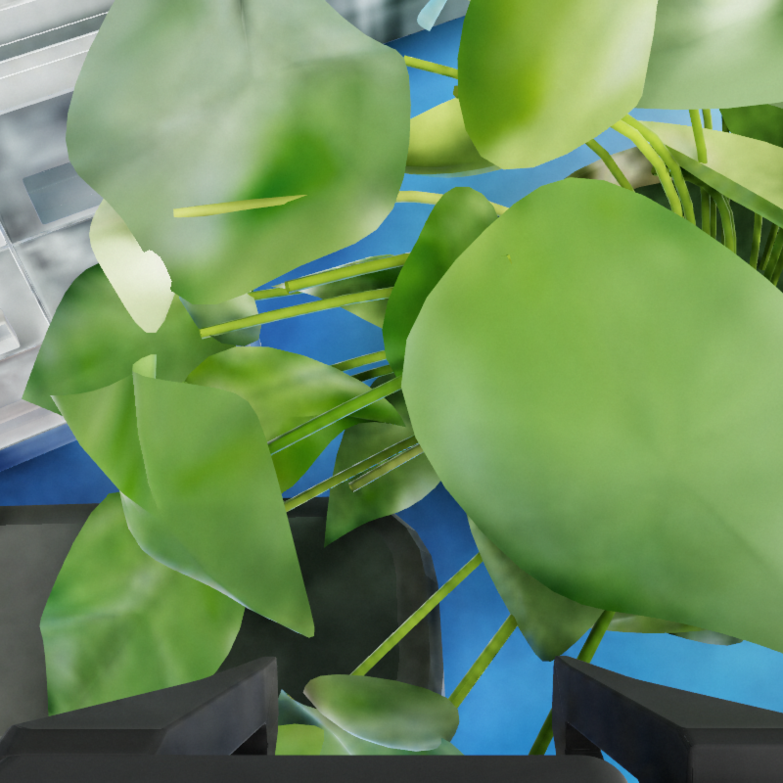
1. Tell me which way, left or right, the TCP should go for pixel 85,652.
left
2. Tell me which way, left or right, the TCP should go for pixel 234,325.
left
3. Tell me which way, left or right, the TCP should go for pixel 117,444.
left
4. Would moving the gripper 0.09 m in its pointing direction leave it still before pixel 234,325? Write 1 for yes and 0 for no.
0
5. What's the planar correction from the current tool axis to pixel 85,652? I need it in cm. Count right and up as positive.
[-9.3, -4.0]
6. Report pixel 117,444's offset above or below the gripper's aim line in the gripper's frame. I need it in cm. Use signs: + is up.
4.0
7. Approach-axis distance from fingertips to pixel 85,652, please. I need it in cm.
9.1
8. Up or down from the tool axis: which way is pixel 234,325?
up
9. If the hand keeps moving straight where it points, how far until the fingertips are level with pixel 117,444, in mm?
25
